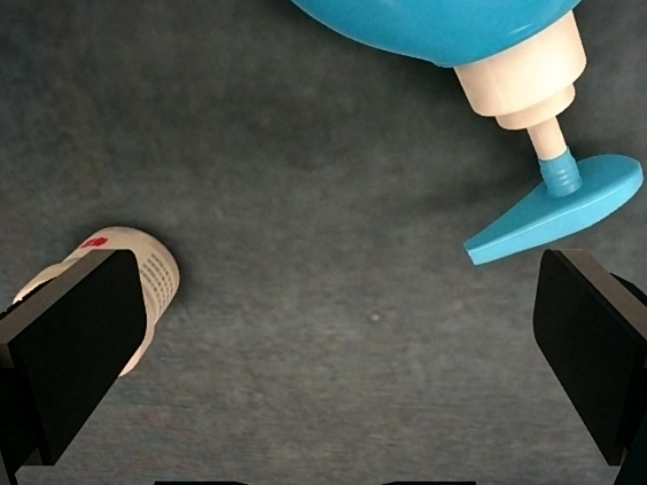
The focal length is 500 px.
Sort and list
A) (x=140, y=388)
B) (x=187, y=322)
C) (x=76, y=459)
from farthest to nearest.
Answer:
(x=76, y=459), (x=140, y=388), (x=187, y=322)

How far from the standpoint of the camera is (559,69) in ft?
0.427

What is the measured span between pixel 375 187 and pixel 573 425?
0.176 metres

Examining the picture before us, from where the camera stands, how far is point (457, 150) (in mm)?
193

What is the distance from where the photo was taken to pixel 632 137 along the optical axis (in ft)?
0.588

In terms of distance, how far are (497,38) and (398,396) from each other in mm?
201

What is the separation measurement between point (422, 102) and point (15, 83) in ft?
0.537

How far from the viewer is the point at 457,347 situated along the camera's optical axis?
0.246m

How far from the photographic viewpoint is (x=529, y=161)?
0.191 meters

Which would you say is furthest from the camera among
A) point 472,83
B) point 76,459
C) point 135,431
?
point 76,459

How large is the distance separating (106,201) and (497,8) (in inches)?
7.31

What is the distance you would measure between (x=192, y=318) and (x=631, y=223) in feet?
0.692

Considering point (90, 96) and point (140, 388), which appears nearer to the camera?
point (90, 96)

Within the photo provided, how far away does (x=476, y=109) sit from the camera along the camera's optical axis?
0.149 meters

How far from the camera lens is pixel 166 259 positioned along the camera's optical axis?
23.6 centimetres

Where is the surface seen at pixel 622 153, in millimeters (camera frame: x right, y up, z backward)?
(115, 35, -183)

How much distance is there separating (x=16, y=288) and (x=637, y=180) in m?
0.288

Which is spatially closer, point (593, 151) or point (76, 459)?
point (593, 151)

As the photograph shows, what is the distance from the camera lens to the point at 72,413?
0.279 feet

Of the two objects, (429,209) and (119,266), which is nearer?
(119,266)

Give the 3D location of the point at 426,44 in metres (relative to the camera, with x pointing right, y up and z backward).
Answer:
(0.027, 0.052, -0.127)

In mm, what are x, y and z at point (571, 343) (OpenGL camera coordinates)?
(45, -18, -87)

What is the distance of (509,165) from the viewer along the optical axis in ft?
0.633
